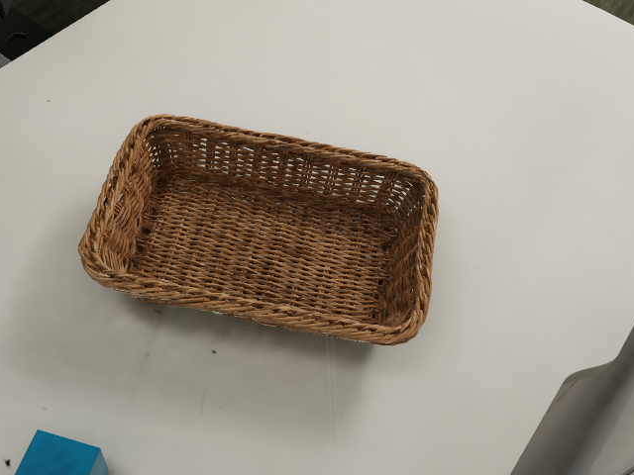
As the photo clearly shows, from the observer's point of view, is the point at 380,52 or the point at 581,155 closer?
the point at 581,155

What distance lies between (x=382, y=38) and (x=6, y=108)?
445 millimetres

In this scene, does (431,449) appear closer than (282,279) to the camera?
Yes

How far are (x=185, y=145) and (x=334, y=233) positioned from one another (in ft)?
0.550

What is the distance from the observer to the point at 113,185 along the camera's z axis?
2.135ft

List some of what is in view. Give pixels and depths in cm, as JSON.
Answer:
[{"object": "basket", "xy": [395, 299], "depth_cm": 66.2}]

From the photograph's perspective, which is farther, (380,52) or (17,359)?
(380,52)

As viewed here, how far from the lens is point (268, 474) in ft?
1.927

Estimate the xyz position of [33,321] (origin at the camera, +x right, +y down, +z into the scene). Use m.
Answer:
(-0.248, 0.073, 0.643)

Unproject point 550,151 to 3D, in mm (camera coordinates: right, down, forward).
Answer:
(262, -96, 828)

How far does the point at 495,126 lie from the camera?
2.766ft

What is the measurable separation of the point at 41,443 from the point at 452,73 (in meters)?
0.614

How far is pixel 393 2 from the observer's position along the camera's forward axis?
95.6 cm

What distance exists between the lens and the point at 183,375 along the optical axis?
62.8 centimetres

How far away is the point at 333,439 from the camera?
0.609 meters

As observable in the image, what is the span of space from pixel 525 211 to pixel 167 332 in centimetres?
38.8

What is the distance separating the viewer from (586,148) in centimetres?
83.7

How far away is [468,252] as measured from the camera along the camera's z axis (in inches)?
28.93
